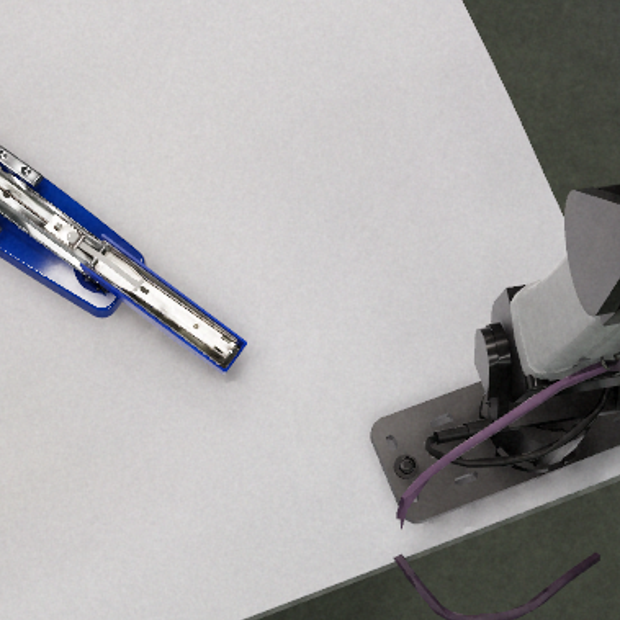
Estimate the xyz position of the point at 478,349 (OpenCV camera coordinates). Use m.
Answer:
(0.100, 0.023, 1.560)

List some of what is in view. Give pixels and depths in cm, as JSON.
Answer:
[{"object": "blue stapler", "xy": [95, 260], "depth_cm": 163.3}]

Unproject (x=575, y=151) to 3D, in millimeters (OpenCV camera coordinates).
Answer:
(243, -146, 2424)

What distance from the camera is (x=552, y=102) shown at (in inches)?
95.91

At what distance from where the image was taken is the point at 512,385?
1548mm

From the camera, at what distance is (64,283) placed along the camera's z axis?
1647 millimetres

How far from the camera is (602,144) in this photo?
2429mm

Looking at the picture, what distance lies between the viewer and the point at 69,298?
1.651m

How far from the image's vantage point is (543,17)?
8.073ft

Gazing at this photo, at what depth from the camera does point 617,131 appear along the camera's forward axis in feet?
7.987

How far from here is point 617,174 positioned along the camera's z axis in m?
2.422
